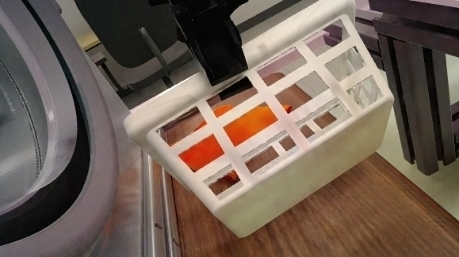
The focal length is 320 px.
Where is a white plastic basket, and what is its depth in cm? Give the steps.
Location: (249, 206)
Edge pixels: (178, 181), (374, 62)
Size in the image = sqrt((374 - 178)^2 + (181 - 62)^2) = 229 px
Physical size: about 11.8 cm
Distance from the camera = focal length * physical size / size in the image = 320 * 11.8 / 229 = 16.5 cm
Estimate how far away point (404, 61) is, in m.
0.286
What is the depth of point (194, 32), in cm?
16.1
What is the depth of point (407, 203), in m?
0.204
